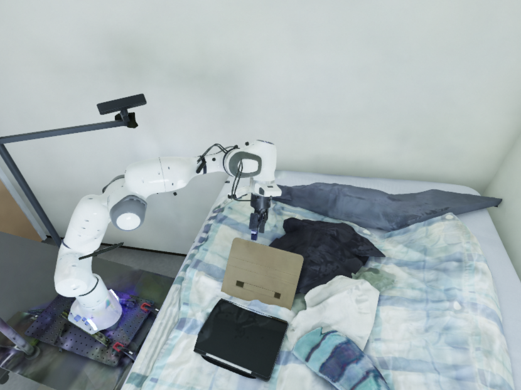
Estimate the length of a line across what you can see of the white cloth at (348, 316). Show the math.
Real size ≈ 22.6 cm
Edges: (306, 308), (373, 321)
Size in pixels = sqrt((373 - 306)^2 + (321 - 308)^2) = 68 px
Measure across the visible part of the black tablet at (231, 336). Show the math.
Real size ≈ 28.6 cm
Edges: (202, 326), (279, 353)
Size in pixels = sqrt((279 - 202)^2 + (353 - 326)^2) = 82 px
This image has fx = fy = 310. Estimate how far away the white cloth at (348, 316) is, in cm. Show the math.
Depth = focal length * real size / size in pixels = 310 * 22.6 / 68 = 103.0 cm
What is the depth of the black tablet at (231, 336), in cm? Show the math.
Depth = focal length * real size / size in pixels = 310 * 28.6 / 82 = 108.1 cm
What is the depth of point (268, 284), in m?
1.17
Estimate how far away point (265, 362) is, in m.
1.02
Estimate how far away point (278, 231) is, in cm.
144.5
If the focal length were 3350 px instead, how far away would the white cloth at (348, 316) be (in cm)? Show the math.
Depth = focal length * real size / size in pixels = 3350 * 22.6 / 68 = 1113.4 cm
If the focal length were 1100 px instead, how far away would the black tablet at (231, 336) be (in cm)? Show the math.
Depth = focal length * real size / size in pixels = 1100 * 28.6 / 82 = 383.7 cm
